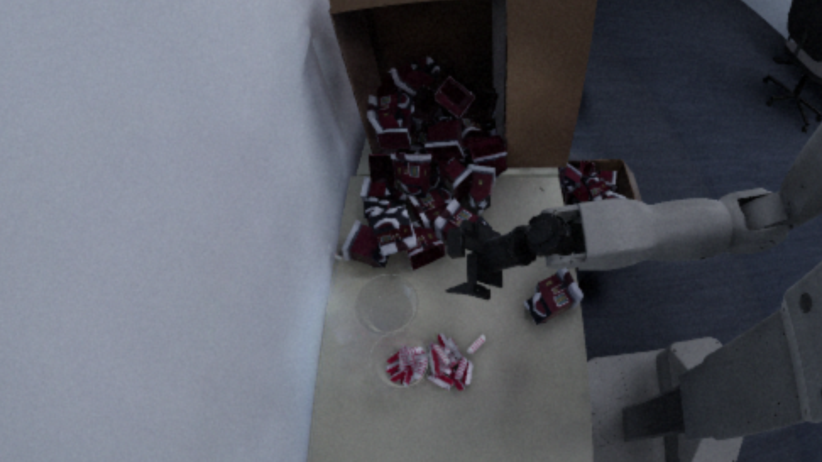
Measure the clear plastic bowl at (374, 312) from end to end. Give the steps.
Actual span ≈ 14.5 cm
Edge pixels: (355, 304), (419, 304)
Apparent span = 419 − 355 = 64 px
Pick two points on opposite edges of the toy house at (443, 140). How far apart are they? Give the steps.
Actual span ≈ 11.7 cm
Edge pixels: (443, 116), (443, 160)
Apparent span = 160 − 116 = 44 px
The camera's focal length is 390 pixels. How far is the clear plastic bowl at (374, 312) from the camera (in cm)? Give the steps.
Distance from the camera = focal length × actual span ÷ apparent span = 390 × 14.5 ÷ 64 = 88.4 cm
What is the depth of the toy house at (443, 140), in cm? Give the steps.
Distance from the camera = focal length × actual span ÷ apparent span = 390 × 11.7 ÷ 44 = 103.7 cm
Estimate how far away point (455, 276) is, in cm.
91.3
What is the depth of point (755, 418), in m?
0.395
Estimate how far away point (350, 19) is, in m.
0.847
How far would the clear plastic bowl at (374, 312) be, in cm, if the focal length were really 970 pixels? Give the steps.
Distance from the camera = focal length × actual span ÷ apparent span = 970 × 14.5 ÷ 64 = 219.8 cm
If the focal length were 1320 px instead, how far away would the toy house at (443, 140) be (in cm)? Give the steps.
Distance from the camera = focal length × actual span ÷ apparent span = 1320 × 11.7 ÷ 44 = 351.0 cm
